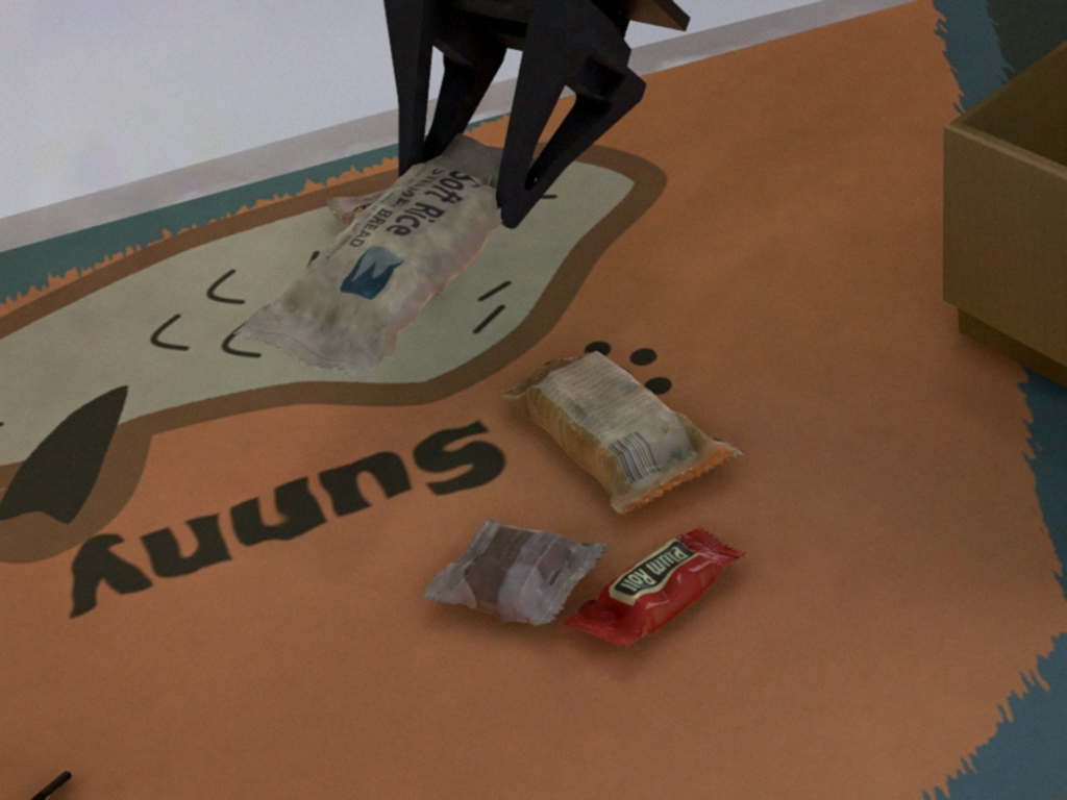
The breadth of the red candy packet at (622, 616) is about 2.4cm.
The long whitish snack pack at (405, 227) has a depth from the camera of 83.8cm.
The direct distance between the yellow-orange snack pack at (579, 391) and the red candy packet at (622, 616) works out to 10.8cm.
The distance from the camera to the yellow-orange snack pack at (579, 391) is 85.1cm.
